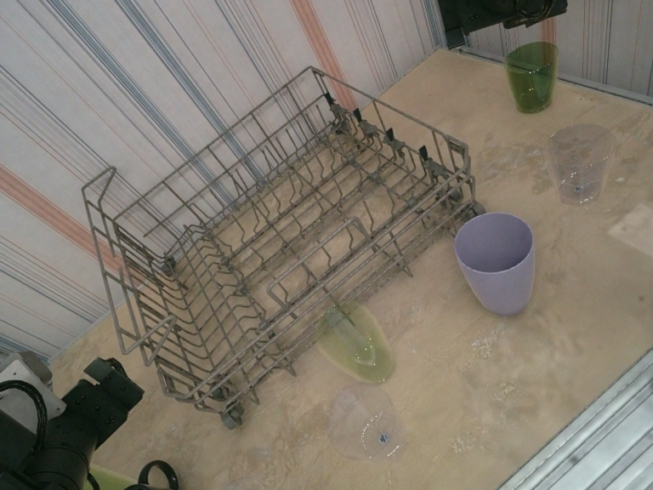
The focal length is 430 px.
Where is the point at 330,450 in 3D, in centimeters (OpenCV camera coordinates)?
(0.5, 26.7, 55.5)

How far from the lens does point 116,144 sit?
0.790m

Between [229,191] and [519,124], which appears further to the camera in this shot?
[229,191]

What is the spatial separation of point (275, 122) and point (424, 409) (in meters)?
0.653

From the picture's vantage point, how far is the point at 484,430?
494 millimetres

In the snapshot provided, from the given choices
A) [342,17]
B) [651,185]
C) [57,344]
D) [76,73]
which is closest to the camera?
[651,185]

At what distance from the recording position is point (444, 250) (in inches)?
25.99

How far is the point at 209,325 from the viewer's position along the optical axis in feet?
2.549

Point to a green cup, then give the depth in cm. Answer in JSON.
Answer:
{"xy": [343, 342], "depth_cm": 58.4}

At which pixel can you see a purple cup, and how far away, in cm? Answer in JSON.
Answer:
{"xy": [489, 241], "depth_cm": 54.9}

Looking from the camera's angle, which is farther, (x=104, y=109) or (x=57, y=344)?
(x=57, y=344)

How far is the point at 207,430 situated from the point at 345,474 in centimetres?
23.8

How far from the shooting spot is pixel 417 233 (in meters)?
0.701

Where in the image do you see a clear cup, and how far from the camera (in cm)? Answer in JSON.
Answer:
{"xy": [360, 412], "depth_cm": 53.2}

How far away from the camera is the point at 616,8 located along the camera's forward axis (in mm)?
668

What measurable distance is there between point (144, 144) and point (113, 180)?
0.093 meters

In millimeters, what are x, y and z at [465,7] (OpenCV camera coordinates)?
(164, -281, 505)

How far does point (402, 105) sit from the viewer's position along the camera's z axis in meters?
0.919

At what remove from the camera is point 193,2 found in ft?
2.407

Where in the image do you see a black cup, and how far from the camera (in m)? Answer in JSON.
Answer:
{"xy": [160, 463], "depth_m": 0.595}

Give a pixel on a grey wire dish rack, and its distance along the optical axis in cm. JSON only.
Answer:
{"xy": [474, 210], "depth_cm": 63.9}

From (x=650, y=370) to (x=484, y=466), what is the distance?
20.8cm
